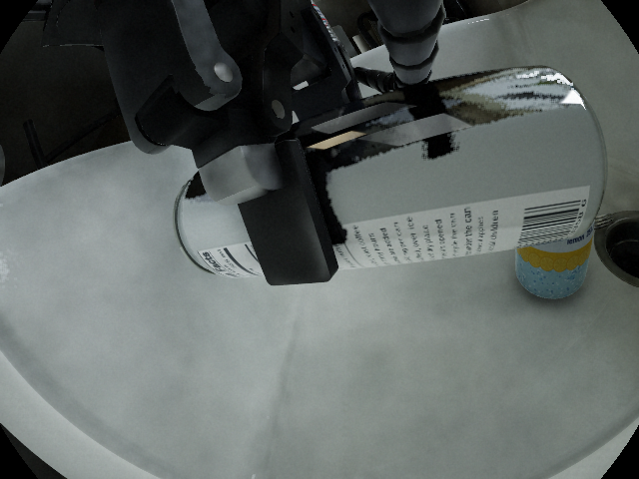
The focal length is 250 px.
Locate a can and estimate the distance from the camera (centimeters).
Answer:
(519, 141), 4.1 centimeters

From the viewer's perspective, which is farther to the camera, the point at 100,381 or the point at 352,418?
the point at 352,418

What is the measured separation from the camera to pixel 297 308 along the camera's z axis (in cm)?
27.3

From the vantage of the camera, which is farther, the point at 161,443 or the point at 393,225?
the point at 161,443

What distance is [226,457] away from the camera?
4.37 inches

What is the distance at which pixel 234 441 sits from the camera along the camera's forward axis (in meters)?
0.124

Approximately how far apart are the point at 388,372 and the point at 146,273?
176 millimetres

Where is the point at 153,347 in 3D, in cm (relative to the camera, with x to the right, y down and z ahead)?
(-9.5, 6.2, 11.4)

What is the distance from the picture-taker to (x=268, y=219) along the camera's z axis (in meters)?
0.066

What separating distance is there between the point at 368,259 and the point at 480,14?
63.0cm

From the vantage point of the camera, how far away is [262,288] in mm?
240

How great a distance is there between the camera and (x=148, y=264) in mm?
136

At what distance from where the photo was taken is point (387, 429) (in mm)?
121

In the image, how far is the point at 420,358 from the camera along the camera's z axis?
0.158 metres

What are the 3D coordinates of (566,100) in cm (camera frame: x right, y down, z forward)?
(5.9, -3.3, 3.3)

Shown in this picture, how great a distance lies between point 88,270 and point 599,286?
1.114ft

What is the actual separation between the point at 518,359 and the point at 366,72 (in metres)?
0.204

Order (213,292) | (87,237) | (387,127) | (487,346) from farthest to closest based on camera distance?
(213,292), (487,346), (87,237), (387,127)
